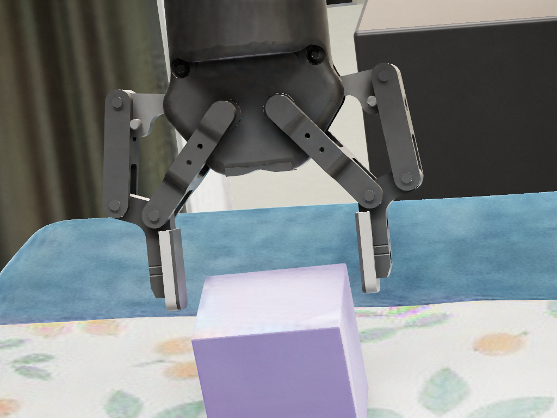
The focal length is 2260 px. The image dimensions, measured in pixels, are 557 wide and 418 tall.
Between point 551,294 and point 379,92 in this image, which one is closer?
point 379,92

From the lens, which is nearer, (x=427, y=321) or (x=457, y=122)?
(x=427, y=321)

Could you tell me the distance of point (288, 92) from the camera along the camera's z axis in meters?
1.04

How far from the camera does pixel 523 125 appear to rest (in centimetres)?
260.3

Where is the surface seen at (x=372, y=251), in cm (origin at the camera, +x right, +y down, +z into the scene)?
(4.3, 2.0, 103.7)

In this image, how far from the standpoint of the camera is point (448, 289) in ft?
3.98

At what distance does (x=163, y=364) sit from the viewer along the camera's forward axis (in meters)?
1.17

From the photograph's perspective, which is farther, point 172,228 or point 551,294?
point 551,294

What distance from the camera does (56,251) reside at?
4.362 feet

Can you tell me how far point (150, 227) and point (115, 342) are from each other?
0.525 ft

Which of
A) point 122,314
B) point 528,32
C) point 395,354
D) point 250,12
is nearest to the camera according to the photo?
point 250,12

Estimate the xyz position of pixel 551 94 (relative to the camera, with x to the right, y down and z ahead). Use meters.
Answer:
(0.312, -0.131, 2.583)

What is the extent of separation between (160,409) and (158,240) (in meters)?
0.11

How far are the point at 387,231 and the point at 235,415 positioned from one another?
0.361ft

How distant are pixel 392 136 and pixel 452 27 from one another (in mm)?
1553

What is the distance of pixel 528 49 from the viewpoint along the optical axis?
2.56 metres

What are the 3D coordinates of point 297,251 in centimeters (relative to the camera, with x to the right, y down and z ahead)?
(1.1, 2.4, 128.5)

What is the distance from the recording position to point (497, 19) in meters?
2.56

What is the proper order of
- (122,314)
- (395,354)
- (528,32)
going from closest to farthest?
(395,354) → (122,314) → (528,32)

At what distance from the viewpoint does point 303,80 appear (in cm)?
103.8

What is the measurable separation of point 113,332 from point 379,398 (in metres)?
0.17

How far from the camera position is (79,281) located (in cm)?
128.6

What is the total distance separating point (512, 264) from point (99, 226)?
0.27m
